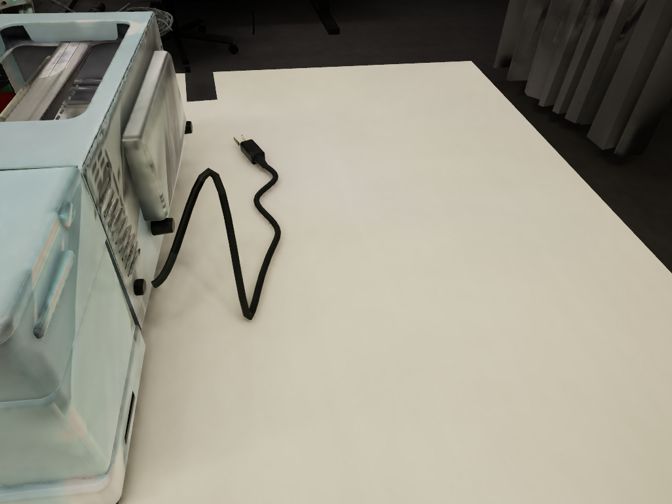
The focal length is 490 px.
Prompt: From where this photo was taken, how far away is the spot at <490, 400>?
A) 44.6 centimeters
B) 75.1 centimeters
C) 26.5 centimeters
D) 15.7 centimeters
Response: A)

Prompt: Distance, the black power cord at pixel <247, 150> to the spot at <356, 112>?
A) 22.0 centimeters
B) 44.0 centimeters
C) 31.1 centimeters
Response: A)

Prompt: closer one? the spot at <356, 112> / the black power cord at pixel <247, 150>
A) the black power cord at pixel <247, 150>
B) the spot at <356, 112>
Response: A)

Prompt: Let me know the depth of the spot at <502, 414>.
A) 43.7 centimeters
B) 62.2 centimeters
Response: A)

